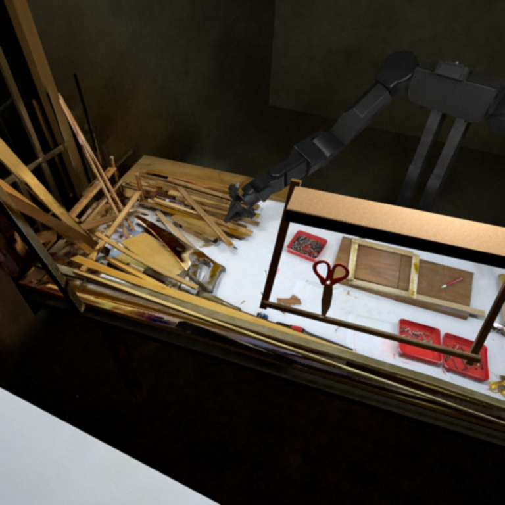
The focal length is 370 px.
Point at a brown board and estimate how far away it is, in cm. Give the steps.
Pixel: (375, 266)
Opposite edges: (355, 261), (399, 271)
Apparent span = √((399 − 355)² + (271 − 261)²) = 45 px
Actual span ≈ 14.4 cm
Distance = focal length × actual span ÷ apparent span = 370 × 14.4 ÷ 45 = 118.4 cm
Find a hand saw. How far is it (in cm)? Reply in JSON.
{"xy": [189, 252], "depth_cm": 126.3}
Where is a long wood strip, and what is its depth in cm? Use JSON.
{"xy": [217, 231], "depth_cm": 131.8}
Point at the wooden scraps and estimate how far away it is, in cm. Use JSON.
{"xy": [98, 212], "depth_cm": 141.8}
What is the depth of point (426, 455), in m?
1.580
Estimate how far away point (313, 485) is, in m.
1.484
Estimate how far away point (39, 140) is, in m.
1.710
